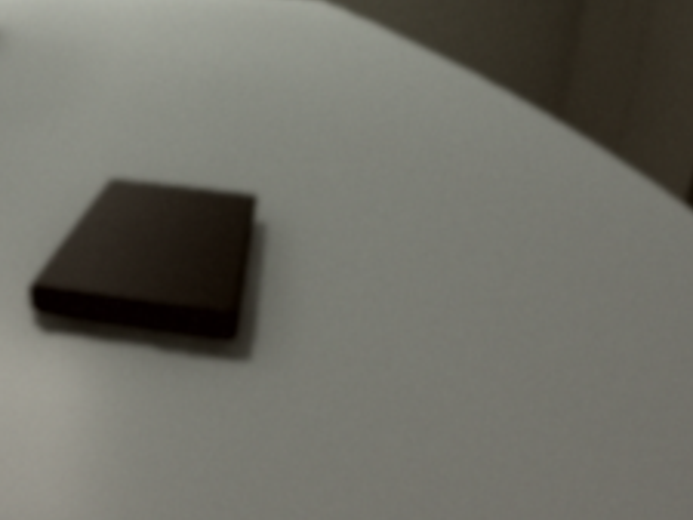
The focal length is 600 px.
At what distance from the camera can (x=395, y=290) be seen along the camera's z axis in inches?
3.31

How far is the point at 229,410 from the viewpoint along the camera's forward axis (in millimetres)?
57

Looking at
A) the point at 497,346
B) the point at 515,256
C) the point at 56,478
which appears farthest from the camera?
the point at 515,256

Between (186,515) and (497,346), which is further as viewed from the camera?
(497,346)

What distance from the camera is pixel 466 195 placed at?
0.125 meters

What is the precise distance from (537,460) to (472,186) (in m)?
0.081

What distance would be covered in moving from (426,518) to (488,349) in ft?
0.098

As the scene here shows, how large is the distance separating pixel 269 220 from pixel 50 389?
2.00 inches

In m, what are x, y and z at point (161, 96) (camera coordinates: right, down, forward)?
(-0.050, -0.046, 0.157)

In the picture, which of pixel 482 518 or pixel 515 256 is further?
pixel 515 256

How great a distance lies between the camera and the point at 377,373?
67 mm

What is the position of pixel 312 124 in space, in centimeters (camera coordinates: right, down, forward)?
(-0.8, -3.5, 15.3)

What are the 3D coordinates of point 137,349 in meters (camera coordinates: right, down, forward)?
(-0.023, 0.010, 0.062)

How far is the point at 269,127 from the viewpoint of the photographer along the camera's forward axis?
144 mm

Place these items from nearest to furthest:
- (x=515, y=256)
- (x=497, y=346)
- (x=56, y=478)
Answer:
(x=56, y=478) < (x=497, y=346) < (x=515, y=256)

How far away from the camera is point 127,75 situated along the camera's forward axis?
17.7 centimetres

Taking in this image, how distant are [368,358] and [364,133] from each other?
0.094 metres

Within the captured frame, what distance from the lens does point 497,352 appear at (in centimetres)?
7.5

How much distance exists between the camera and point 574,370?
0.245ft

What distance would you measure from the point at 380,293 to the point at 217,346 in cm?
2.6

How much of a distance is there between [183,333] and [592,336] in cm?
5.8

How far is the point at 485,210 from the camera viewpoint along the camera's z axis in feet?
0.390
